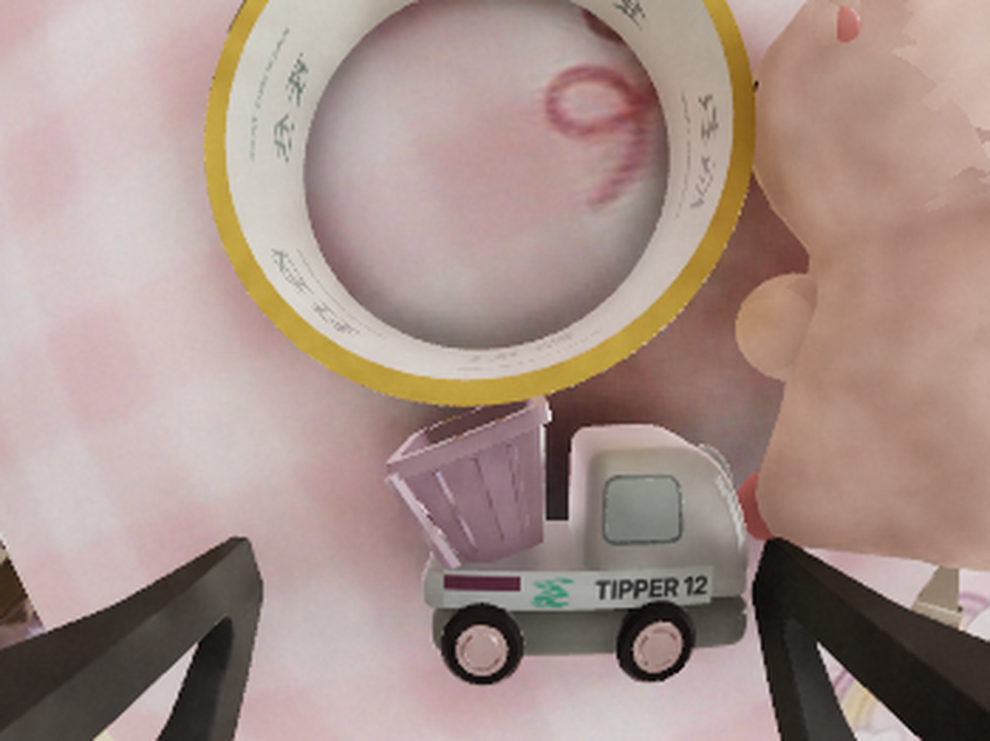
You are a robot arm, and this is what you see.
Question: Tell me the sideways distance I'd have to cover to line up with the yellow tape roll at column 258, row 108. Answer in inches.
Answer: 1.7 inches left

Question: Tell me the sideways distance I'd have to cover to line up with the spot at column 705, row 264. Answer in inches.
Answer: 1.1 inches right

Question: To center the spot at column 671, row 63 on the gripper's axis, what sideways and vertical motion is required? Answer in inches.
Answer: 1.2 inches right and 3.2 inches up

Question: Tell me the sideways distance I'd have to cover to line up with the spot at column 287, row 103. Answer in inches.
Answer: 1.6 inches left

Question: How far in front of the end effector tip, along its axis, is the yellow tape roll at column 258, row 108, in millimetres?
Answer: 26 millimetres

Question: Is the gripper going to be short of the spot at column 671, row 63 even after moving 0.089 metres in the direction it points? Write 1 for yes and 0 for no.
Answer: 0

